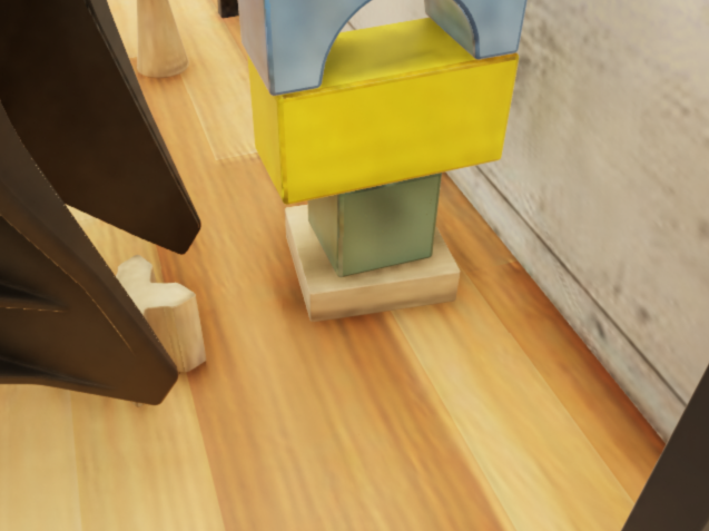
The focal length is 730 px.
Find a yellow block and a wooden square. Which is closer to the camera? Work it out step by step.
Yellow block: at (373, 128), depth ≈ 17.2 cm
Wooden square: at (366, 289), depth ≈ 20.5 cm
Depths: 17.2 < 20.5
Closer to the camera: yellow block
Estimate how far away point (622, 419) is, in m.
0.180
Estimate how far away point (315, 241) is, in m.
0.219
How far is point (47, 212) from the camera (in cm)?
12.4
